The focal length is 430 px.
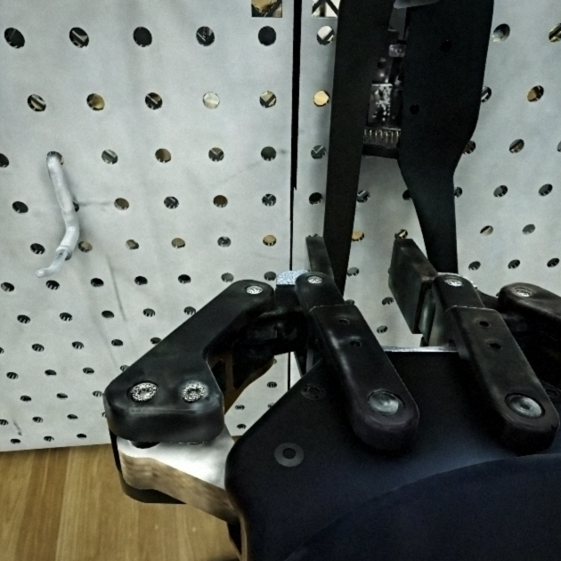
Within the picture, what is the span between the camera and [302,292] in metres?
0.121

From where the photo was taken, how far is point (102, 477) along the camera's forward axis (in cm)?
33.0

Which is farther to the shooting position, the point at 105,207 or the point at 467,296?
the point at 105,207

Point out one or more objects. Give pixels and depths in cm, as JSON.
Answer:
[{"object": "black pliers", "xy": [446, 83], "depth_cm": 16.1}]

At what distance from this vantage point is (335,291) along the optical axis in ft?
0.399

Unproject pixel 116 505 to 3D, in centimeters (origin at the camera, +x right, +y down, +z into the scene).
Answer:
(-12.1, 16.5, 31.5)

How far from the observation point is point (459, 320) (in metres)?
0.103

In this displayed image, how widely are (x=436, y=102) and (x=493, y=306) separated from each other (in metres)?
0.085

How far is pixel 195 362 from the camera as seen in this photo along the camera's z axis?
9.3cm

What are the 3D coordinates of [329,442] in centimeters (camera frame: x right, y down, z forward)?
(0.9, 2.9, 7.8)

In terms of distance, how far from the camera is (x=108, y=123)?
7.65 inches

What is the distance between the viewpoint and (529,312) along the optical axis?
119mm

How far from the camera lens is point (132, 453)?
0.271 feet

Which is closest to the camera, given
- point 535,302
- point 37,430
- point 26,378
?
point 535,302

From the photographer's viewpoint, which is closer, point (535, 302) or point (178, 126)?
point (535, 302)

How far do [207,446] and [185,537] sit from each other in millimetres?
264

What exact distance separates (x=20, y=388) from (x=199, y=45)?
26.0 centimetres

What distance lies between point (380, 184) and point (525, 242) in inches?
4.07
